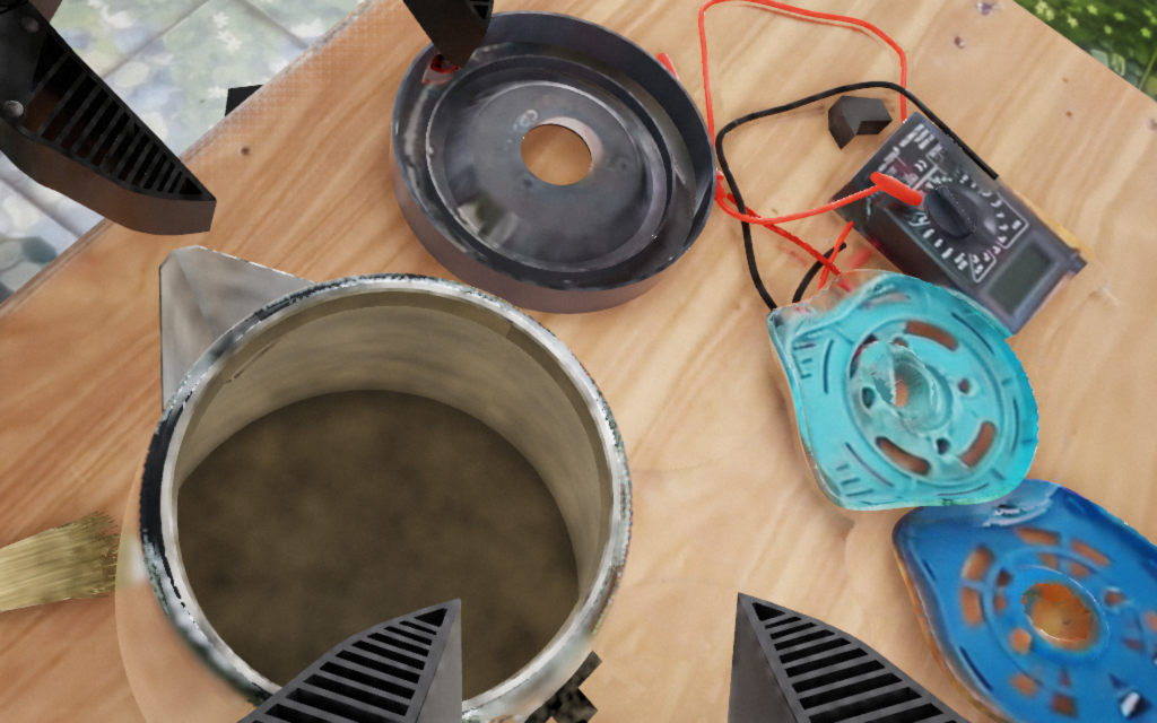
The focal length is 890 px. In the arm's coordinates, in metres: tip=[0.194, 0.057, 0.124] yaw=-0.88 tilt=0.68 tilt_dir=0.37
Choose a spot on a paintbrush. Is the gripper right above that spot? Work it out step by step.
Paintbrush: pixel (71, 569)
Spot straight below the gripper: (543, 679)
Error right in the image ≈ -0.132 m
Error up in the image ≈ 0.043 m
Image right, in the arm's axes = (cos(yaw), sin(yaw)) = (cos(-0.88), sin(-0.88)) = (0.637, -0.771)
Image up, in the arm's axes = (-sin(yaw), cos(yaw)) = (0.771, 0.637)
Move = error right × image right + error up × image up = -0.132 × (0.637, -0.771) + 0.043 × (0.771, 0.637) = (-0.051, 0.129) m
New position = tip + move = (0.194, 0.057) + (-0.051, 0.129) = (0.143, 0.186) m
Length of the move = √((-0.051)² + 0.129²) = 0.139 m
Lined up (within 0.02 m)? 0.139 ≥ 0.02, so no
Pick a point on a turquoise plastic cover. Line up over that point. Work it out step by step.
Turquoise plastic cover: pixel (929, 433)
Spot straight below the gripper: (543, 679)
Error right in the image ≈ 0.219 m
Error up in the image ≈ 0.121 m
Image right, in the arm's axes = (cos(yaw), sin(yaw)) = (cos(-0.88), sin(-0.88)) = (0.637, -0.771)
Image up, in the arm's axes = (-sin(yaw), cos(yaw)) = (0.771, 0.637)
Move = error right × image right + error up × image up = 0.219 × (0.637, -0.771) + 0.121 × (0.771, 0.637) = (0.233, -0.092) m
New position = tip + move = (0.194, 0.057) + (0.233, -0.092) = (0.427, -0.035) m
Length of the move = √(0.233² + (-0.092)²) = 0.251 m
Already lined up (within 0.02 m)? 0.251 ≥ 0.02, so no
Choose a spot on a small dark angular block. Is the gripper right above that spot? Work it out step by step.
Small dark angular block: pixel (866, 114)
Spot straight below the gripper: (543, 679)
Error right in the image ≈ 0.211 m
Error up in the image ≈ 0.304 m
Image right, in the arm's axes = (cos(yaw), sin(yaw)) = (cos(-0.88), sin(-0.88)) = (0.637, -0.771)
Image up, in the arm's axes = (-sin(yaw), cos(yaw)) = (0.771, 0.637)
Move = error right × image right + error up × image up = 0.211 × (0.637, -0.771) + 0.304 × (0.771, 0.637) = (0.369, 0.031) m
New position = tip + move = (0.194, 0.057) + (0.369, 0.031) = (0.563, 0.088) m
Length of the move = √(0.369² + 0.031²) = 0.370 m
Lined up (within 0.02 m)? 0.370 ≥ 0.02, so no
